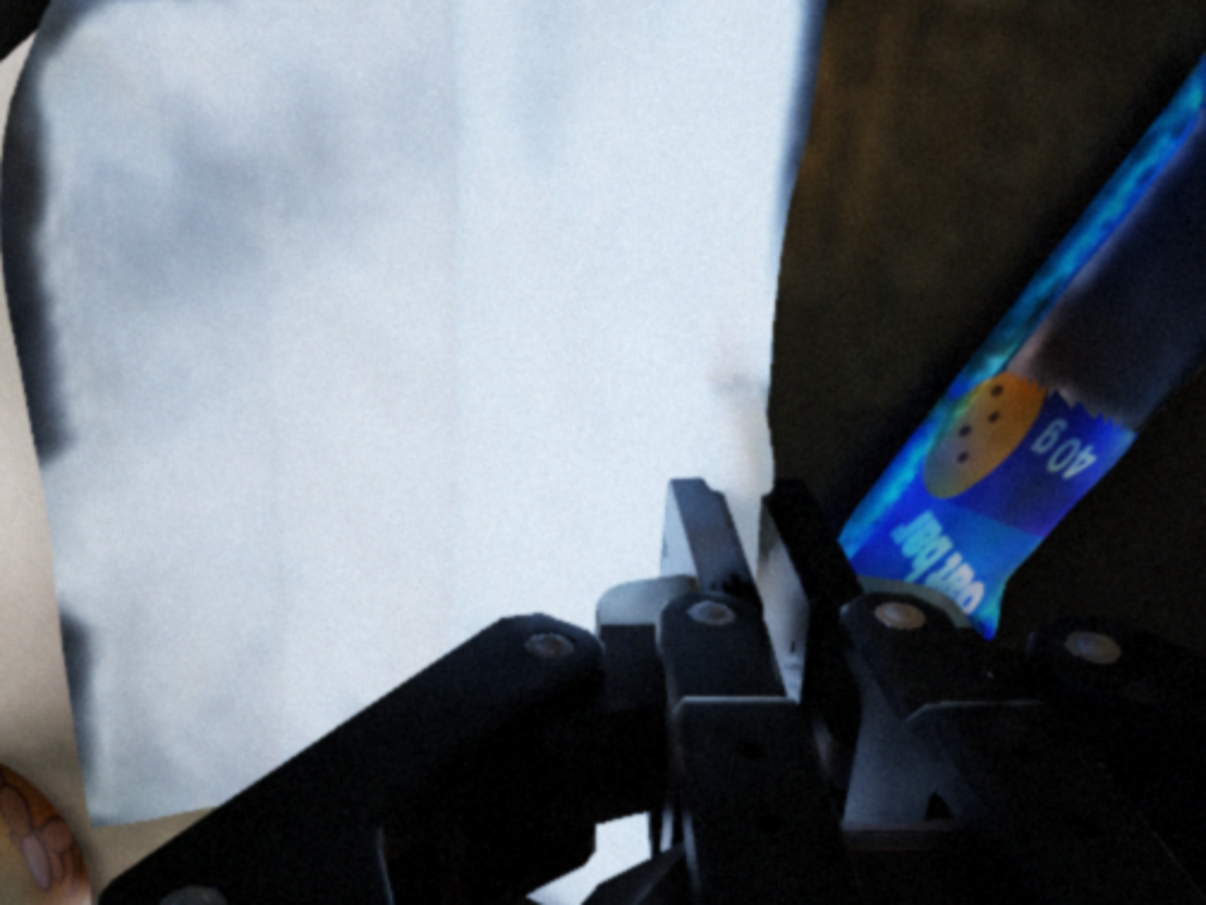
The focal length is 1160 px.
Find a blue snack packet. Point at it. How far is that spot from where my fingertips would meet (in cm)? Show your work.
Where the fingertips would meet: at (727, 543), depth ≈ 17.1 cm
Blue snack packet: at (1051, 367), depth ≈ 24.3 cm
Ahead = object depth − fingertip depth = 24.3 − 17.1 = 7.2 cm
Right of the fingertips ≈ 8.4 cm
Down from the fingertips ≈ -3.8 cm
Total distance = √(ahead² + right² + down²) = √(7.2² + 8.4² + (-3.8)²) = 11.7 cm
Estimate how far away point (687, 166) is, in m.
0.17
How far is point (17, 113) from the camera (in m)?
0.20
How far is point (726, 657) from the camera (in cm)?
11.7
